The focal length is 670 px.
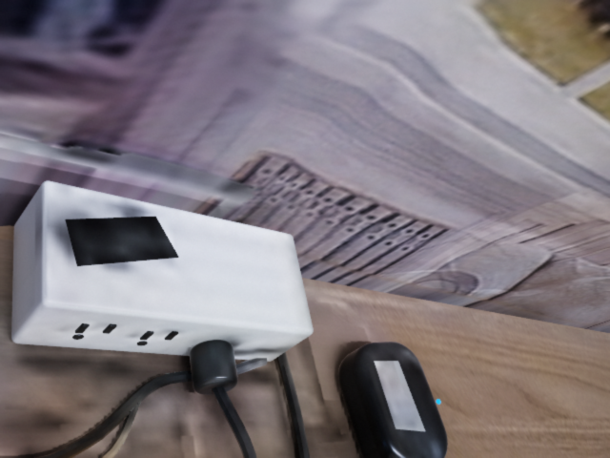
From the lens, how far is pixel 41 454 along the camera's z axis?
0.897 feet

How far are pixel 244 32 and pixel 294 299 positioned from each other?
0.143 metres

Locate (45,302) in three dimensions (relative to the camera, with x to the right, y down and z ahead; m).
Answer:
(-0.103, 0.029, 0.265)

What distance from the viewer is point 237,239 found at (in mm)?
348

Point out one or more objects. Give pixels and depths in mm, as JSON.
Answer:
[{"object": "white box", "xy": [213, 307], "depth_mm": 314}]

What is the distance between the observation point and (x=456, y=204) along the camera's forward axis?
0.392 m

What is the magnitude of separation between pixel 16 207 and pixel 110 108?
96mm

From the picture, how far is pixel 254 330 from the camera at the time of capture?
0.329m

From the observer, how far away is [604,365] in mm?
624

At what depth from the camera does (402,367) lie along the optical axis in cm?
40.1

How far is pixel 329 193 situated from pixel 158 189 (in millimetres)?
96

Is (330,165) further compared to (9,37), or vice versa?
(330,165)

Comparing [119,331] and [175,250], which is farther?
[175,250]

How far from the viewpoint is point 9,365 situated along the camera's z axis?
0.284 meters

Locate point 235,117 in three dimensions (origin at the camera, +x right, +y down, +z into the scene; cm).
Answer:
(-3.3, -5.3, 32.1)

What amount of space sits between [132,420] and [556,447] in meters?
0.347

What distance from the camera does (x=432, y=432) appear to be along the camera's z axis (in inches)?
15.28

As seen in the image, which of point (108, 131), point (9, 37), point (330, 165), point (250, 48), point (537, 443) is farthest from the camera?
point (537, 443)
